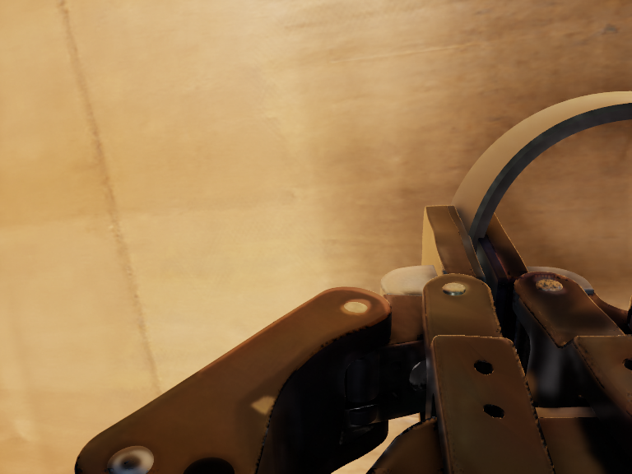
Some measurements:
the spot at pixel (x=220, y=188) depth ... 26 cm
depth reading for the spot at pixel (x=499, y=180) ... 15 cm
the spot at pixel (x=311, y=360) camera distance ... 11 cm
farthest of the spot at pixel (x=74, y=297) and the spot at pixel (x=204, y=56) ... the spot at pixel (x=74, y=297)
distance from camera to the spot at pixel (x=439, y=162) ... 23 cm
